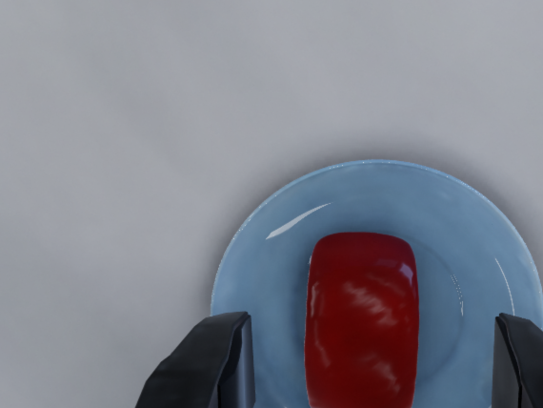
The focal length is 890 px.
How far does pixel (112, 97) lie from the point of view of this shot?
0.252 metres
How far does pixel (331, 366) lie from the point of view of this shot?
0.232 metres
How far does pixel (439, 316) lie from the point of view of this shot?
0.255 metres
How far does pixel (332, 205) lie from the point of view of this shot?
0.249 metres
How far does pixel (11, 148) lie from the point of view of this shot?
0.258 metres
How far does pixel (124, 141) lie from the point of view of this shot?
0.254 metres
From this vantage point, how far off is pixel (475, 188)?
0.247 metres
